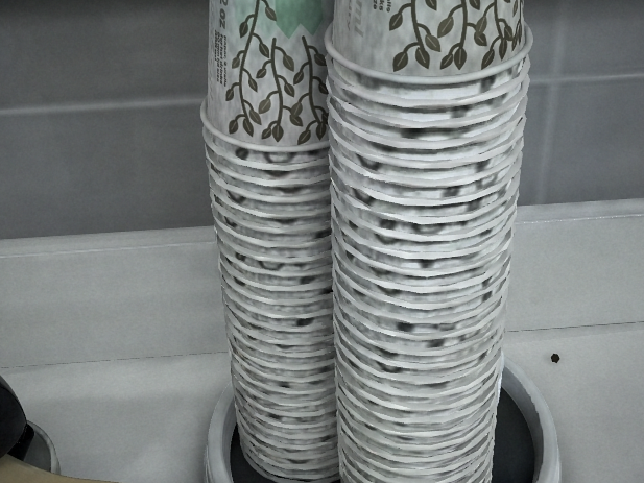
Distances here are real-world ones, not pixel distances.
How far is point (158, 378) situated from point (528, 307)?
0.280 m

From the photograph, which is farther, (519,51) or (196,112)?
(196,112)

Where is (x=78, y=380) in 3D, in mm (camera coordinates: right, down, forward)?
(-178, 102, 725)

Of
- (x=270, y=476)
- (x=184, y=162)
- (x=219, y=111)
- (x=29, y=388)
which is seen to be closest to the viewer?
(x=219, y=111)

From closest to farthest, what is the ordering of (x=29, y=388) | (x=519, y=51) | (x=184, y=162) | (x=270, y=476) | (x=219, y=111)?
(x=519, y=51)
(x=219, y=111)
(x=270, y=476)
(x=184, y=162)
(x=29, y=388)

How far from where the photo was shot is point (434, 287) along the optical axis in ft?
1.466

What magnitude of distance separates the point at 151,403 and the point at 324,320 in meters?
0.216

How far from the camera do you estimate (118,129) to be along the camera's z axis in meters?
0.646

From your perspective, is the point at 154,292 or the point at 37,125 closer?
the point at 37,125

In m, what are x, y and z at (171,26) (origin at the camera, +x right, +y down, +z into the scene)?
(-0.092, -0.132, 0.605)

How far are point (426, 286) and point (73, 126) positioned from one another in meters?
0.300

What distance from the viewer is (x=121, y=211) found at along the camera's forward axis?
26.95 inches

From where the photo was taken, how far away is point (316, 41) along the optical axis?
451 millimetres

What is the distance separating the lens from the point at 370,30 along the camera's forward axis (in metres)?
0.390

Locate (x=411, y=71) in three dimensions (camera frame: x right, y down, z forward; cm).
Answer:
(3.6, -6.7, 38.9)

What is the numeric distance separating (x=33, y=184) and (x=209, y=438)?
8.17 inches

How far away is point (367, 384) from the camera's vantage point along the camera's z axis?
49.4cm

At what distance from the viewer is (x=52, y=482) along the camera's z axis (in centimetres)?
48.4

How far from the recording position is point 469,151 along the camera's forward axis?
1.352 ft

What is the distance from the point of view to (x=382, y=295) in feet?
1.502

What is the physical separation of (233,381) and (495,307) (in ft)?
0.630

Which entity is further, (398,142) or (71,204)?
(71,204)

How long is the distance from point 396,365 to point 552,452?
18.9 centimetres
